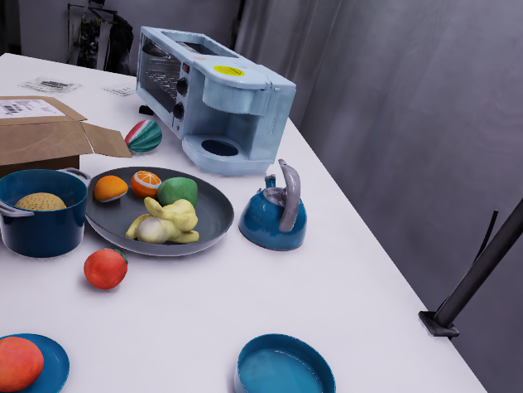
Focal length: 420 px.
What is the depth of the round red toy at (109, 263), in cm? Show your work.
Physical size ≈ 5.6 cm
Edges: (90, 283), (121, 252)
Size in the image = √((121 - 90)² + (283 - 252)²) = 44 px
Distance from the camera = focal length × physical size / size in the image = 420 × 5.6 / 44 = 53.5 cm
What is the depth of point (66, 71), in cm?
128.5
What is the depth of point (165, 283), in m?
0.58
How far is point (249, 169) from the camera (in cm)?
92.5
